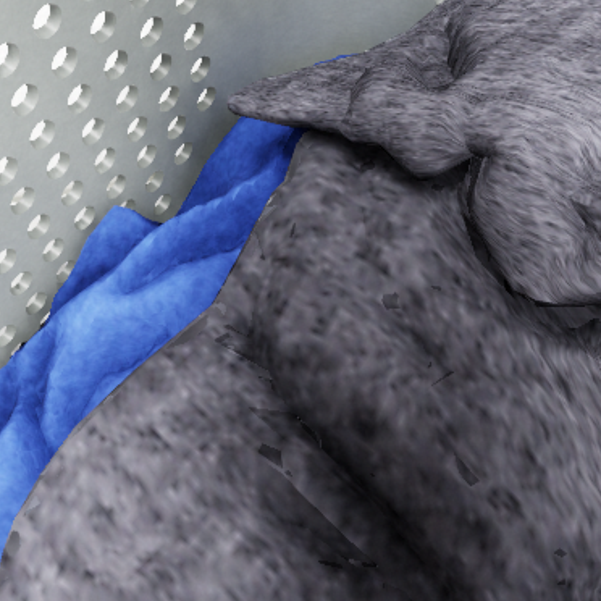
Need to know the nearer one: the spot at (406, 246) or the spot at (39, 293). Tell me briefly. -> I'd say the spot at (406, 246).
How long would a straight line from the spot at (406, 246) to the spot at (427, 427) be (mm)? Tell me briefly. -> I'd say 35 millimetres.
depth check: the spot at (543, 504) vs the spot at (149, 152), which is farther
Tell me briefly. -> The spot at (149, 152) is the more distant one.
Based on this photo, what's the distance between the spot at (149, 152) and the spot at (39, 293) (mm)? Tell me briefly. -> That's roughly 41 millimetres.
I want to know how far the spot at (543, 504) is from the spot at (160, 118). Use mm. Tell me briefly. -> They're about 116 millimetres apart.
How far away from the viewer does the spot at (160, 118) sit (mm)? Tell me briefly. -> Close to 193 millimetres.
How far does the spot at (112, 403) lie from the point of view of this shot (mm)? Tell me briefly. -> It's roughly 161 millimetres from the lens.
